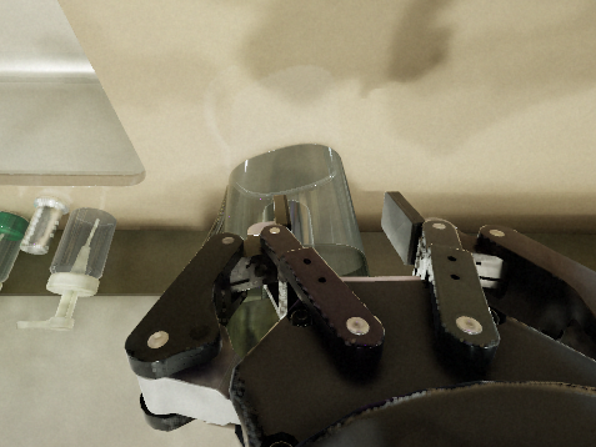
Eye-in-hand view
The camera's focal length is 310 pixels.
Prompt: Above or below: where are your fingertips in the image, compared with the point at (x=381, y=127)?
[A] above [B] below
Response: [B] below

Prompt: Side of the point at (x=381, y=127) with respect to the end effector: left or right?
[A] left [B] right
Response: [B] right

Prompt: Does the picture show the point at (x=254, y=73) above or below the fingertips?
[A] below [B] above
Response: [B] above

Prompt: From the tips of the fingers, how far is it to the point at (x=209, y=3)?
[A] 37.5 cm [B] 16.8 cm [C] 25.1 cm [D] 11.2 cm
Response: [B] 16.8 cm

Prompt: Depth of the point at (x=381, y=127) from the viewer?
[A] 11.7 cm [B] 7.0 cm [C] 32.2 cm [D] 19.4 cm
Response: [C] 32.2 cm

